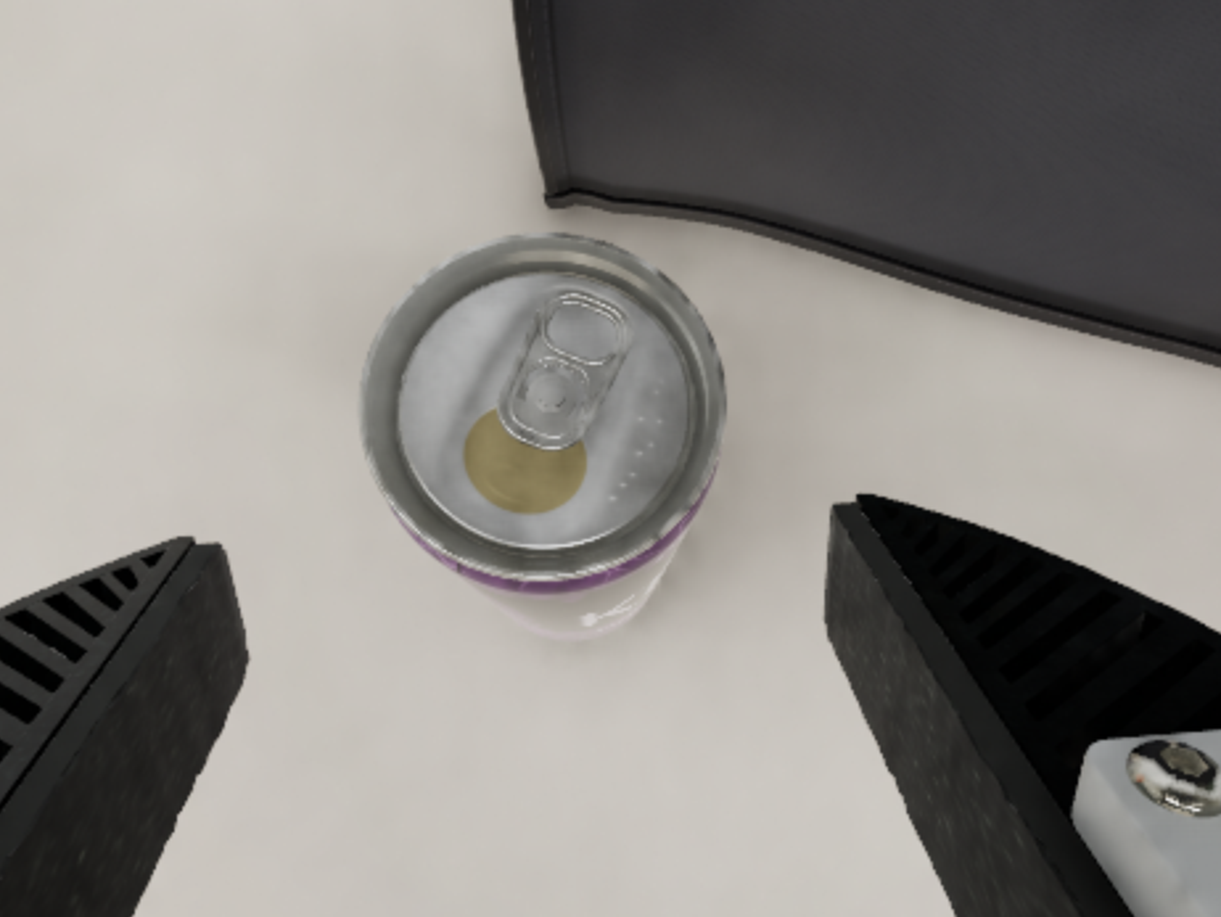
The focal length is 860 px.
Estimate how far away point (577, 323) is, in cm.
13.5
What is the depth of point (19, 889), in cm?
7.2
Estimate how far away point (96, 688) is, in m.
0.09
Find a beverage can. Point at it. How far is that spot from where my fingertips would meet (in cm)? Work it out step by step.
Where the fingertips would meet: at (540, 578), depth ~ 12.8 cm
Beverage can: at (551, 453), depth ~ 13.0 cm
Ahead = object depth - fingertip depth = 13.0 - 12.8 = 0.2 cm
Right of the fingertips ~ 0.1 cm
Down from the fingertips ~ -1.9 cm
Distance = sqrt(ahead**2 + right**2 + down**2) = sqrt(0.2**2 + 0.1**2 + (-1.9)**2) = 1.9 cm
